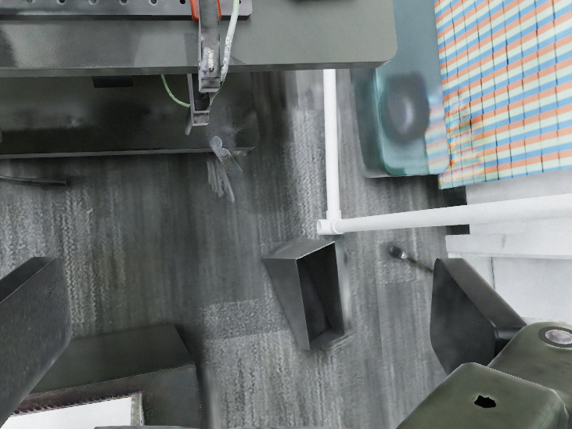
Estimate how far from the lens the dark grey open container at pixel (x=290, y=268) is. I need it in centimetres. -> Close to 120.1 cm.
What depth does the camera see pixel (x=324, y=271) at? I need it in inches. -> Looks like 50.5 in.
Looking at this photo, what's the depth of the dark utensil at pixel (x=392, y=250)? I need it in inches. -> About 59.1 in from the camera.
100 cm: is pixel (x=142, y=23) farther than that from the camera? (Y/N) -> N
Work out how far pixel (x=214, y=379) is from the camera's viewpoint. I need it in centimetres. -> 137.0 cm from the camera.
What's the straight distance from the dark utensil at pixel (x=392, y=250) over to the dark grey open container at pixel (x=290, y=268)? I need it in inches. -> 16.3 in or so.
